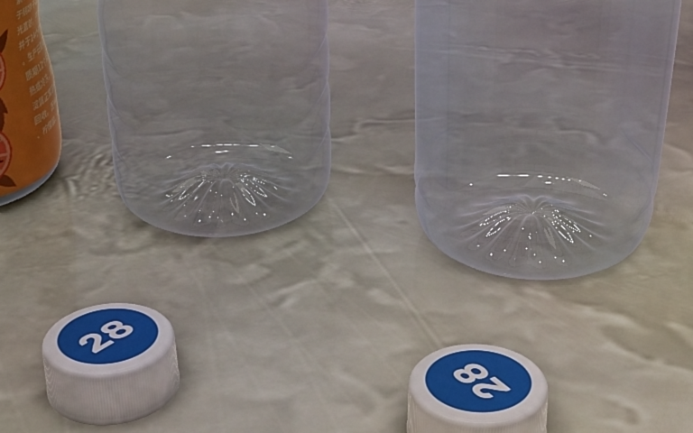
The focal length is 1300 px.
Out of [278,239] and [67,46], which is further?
[67,46]

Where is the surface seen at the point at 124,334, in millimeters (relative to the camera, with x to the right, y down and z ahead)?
(-51, 27, 297)

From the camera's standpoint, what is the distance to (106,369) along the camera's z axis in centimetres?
28.6

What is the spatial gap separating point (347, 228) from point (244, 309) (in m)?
0.049

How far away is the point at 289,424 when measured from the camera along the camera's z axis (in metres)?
0.290

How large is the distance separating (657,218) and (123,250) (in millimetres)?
151

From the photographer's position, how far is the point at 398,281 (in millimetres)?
343

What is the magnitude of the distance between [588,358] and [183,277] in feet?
0.356

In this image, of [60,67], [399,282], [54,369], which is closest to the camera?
[54,369]

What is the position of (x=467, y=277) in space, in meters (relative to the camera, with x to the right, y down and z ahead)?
(0.032, 0.016, 0.344)

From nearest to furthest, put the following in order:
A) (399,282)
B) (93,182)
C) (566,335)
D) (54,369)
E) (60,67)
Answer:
(54,369)
(566,335)
(399,282)
(93,182)
(60,67)

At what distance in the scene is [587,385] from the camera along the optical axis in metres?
0.301

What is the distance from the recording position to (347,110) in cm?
44.1

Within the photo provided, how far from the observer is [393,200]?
0.383 metres

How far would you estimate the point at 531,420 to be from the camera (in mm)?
272

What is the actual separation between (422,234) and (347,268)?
27 millimetres

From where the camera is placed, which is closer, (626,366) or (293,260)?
(626,366)

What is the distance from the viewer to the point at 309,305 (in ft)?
1.093

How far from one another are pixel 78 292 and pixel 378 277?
0.078m

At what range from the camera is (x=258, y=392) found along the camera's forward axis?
0.301 meters

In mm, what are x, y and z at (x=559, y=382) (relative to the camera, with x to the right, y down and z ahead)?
(49, 39, 302)

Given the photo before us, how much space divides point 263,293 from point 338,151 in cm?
8.7

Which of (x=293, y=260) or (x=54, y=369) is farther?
(x=293, y=260)
